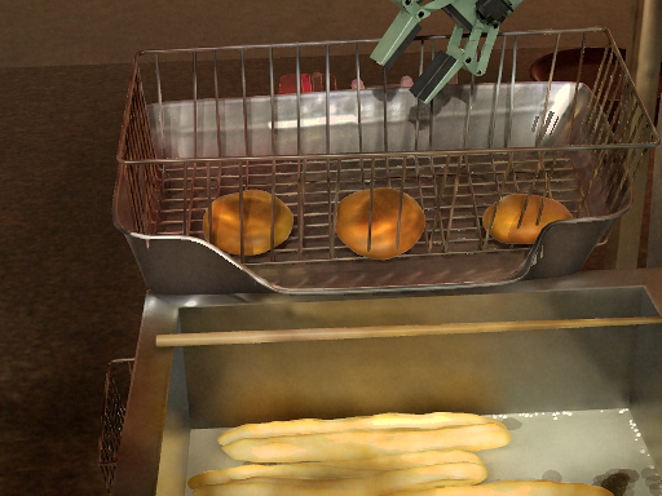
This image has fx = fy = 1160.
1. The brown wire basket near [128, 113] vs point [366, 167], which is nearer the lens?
The brown wire basket near [128, 113]
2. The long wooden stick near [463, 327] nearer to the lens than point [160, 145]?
Yes
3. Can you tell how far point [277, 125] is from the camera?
1305 mm
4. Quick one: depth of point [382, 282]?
1135 mm
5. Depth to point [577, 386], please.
1171 mm
